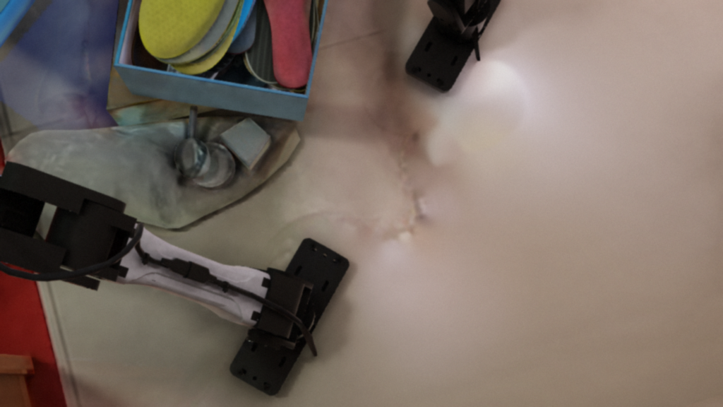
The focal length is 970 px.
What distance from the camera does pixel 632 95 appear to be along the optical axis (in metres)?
1.342

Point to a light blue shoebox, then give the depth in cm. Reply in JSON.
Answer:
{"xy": [229, 97], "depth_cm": 116.0}

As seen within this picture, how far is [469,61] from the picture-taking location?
134.1cm

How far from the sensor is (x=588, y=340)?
4.196 ft

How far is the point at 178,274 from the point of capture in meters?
1.007

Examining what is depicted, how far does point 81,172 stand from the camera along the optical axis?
1.241 m

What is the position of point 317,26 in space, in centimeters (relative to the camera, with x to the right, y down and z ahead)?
(-5.5, -21.9, 120.4)

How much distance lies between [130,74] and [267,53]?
0.547 ft

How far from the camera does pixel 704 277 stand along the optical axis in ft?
4.266

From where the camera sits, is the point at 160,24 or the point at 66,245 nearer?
the point at 66,245

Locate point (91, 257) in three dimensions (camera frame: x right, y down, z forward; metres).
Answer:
(-0.260, 0.052, 0.936)

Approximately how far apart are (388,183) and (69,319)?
0.453 m

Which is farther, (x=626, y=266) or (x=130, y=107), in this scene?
(x=626, y=266)

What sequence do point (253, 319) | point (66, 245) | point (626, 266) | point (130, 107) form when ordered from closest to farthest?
point (66, 245), point (253, 319), point (130, 107), point (626, 266)

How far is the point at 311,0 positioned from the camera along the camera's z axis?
1202 millimetres

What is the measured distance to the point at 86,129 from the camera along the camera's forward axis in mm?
1284

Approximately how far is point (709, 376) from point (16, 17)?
0.959 metres

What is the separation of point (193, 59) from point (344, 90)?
0.880ft
